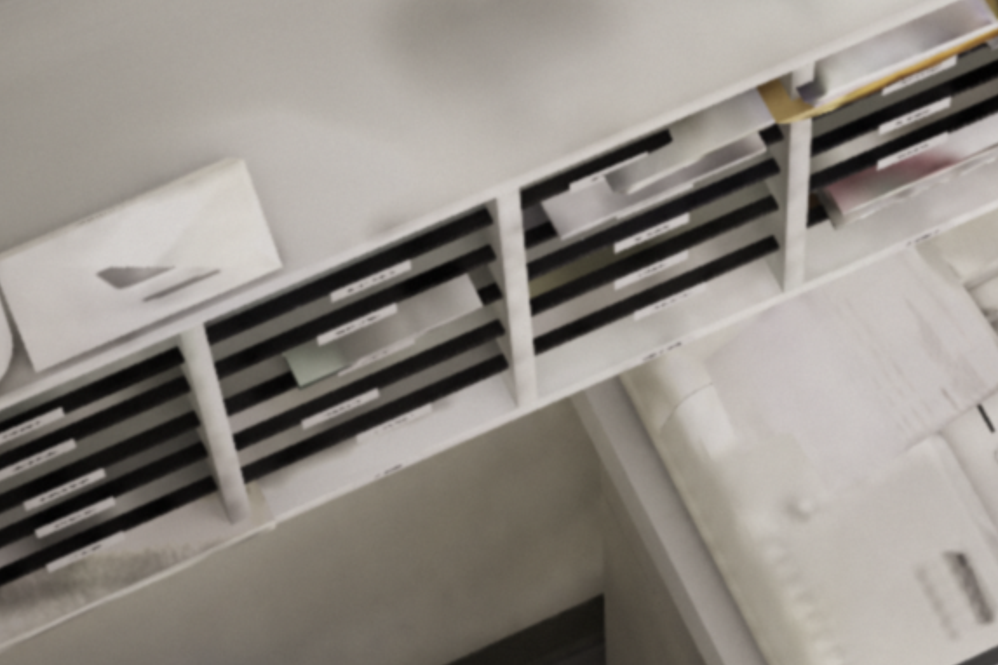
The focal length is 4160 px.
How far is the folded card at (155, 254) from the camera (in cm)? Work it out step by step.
Real size ≈ 19.1 cm
Endpoints: (12, 315), (261, 210)
Apparent size = √((261 - 12)² + (315 - 210)²) = 270 px
Depth = focal length × real size / apparent size = 4160 × 19.1 / 270 = 294.3 cm
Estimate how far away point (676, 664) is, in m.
4.206
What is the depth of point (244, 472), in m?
3.316
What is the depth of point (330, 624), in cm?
445.7
